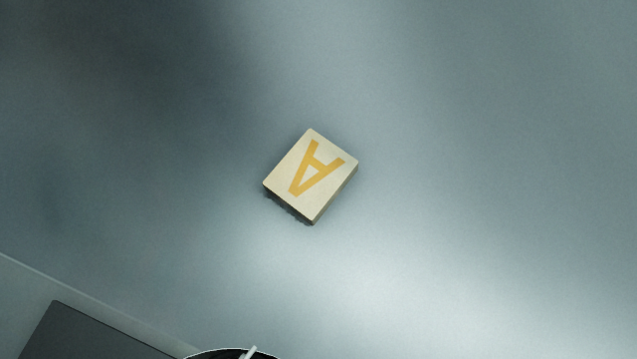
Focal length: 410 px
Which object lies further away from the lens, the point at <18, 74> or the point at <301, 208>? The point at <18, 74>.
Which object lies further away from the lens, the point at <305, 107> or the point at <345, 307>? The point at <305, 107>.
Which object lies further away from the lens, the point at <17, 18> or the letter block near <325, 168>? The point at <17, 18>.
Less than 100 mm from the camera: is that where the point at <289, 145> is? No.
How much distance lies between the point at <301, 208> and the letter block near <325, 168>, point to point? 21 mm.
